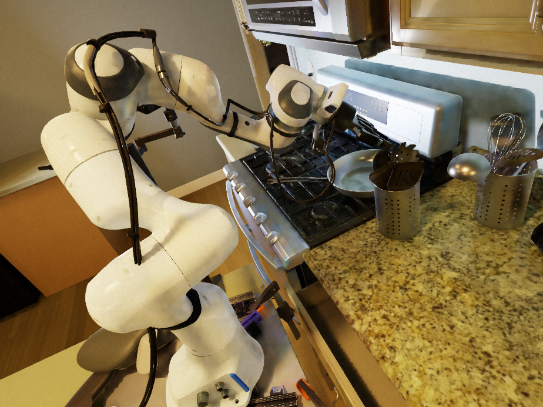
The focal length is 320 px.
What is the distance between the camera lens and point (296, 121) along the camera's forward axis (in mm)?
723

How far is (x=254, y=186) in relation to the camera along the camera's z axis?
131.8 cm

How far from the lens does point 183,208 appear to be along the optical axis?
1.705 feet

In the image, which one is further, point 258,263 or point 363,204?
point 258,263

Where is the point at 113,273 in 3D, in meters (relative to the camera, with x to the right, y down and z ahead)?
(-0.224, 0.100, 0.461)

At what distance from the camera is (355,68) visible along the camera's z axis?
143.6 cm

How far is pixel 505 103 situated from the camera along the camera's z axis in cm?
85.8

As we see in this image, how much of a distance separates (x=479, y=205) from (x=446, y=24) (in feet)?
1.651

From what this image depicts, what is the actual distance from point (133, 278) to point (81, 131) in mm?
246

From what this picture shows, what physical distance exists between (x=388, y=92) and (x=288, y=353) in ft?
2.884

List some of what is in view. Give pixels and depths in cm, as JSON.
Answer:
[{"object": "dark spaghetti fork", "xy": [405, 150], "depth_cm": 86.1}, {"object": "dark brown slotted spatula", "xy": [416, 166], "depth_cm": 73.4}, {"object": "silver utensil holder", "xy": [410, 217], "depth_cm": 85.8}, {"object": "stove grate", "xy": [325, 207], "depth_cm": 107.9}]

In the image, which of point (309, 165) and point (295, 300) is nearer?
point (295, 300)

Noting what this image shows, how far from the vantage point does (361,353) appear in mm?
856

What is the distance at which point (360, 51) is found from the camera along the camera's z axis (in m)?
0.720

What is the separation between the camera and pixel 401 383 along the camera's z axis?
62.4 cm

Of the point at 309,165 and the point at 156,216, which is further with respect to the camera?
the point at 309,165

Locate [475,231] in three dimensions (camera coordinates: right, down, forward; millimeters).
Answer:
(561, 77, 864)

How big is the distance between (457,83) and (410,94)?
0.465 ft
